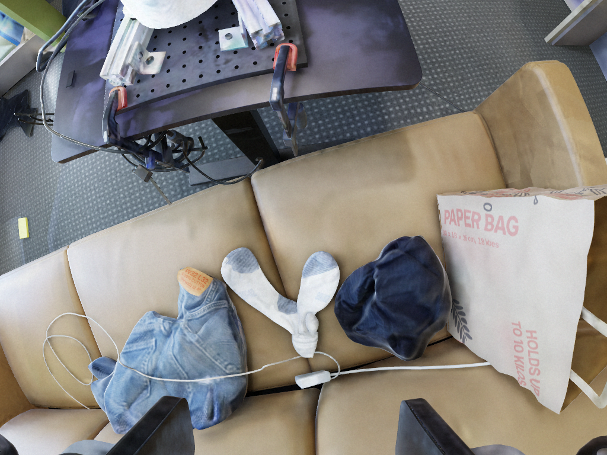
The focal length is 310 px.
Find the real distance, not the image one, between the white charger at 308,379 and the surface at 418,86. Measure in centimeters. 111.5cm
Compute the depth of the dark navy cloth at 373,314 in camera coordinates. Measure in centimeters. 55.0cm
Compute the norm of the vector from the white socks at 306,334 to the surface at 303,369. Measure in centimeters. 11.2cm
How much farther than the cord at 58,45 is the white charger at 308,379 from the camera? Measure in centimeters. 31.2cm
What's the distance to the white socks at 306,334 from the camera position? Measure in centimeters. 64.1cm
Depth of the surface at 206,429 from the viewer? Measure in centimeters. 52.4cm
What is the depth value of the surface at 41,149? Measure in centimeters. 119.3cm
Need depth of the surface at 529,296 from the camera. Measure in centimeters. 34.5cm
